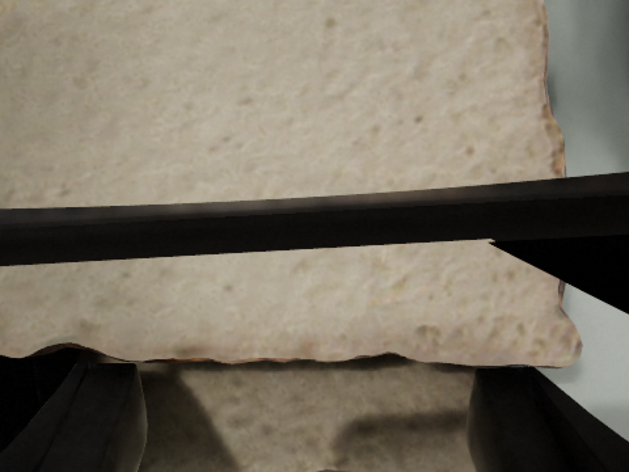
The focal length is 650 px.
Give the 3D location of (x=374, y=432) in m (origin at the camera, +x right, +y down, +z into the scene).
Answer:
(0.014, 0.046, 0.154)

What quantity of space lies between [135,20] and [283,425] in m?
0.097

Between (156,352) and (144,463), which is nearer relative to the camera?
(156,352)

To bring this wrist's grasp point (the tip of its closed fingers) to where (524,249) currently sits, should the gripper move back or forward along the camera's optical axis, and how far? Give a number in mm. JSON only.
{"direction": "back", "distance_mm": 118}

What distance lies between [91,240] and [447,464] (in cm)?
14.7

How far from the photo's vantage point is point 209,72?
0.136 metres

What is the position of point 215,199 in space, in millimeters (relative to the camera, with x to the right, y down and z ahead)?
(-20, -7, 134)

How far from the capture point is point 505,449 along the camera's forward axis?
11.6 centimetres

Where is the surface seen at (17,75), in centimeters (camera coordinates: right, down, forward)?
(-6.2, -3.4, 13.6)

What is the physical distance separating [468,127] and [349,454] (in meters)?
0.080

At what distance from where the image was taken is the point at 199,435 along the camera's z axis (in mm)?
153

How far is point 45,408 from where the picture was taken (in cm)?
12.0

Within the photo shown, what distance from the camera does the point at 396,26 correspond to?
135mm

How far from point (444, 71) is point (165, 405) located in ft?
0.318

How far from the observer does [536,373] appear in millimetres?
134

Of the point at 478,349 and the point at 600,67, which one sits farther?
the point at 600,67

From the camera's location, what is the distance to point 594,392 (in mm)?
170

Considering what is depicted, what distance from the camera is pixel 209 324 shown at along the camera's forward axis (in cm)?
13.2

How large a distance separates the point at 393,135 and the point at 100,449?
8.1 cm

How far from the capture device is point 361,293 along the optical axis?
13.2 cm

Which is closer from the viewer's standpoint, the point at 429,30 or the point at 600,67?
the point at 429,30

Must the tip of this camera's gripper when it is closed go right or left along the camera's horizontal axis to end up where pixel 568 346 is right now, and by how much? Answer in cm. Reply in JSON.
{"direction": "right", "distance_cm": 5.2}

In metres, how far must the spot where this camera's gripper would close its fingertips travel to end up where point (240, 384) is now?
0.019

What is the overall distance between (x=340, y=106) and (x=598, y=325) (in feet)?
0.294

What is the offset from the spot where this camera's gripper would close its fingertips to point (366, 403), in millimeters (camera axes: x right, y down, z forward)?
(14, 3, 13)
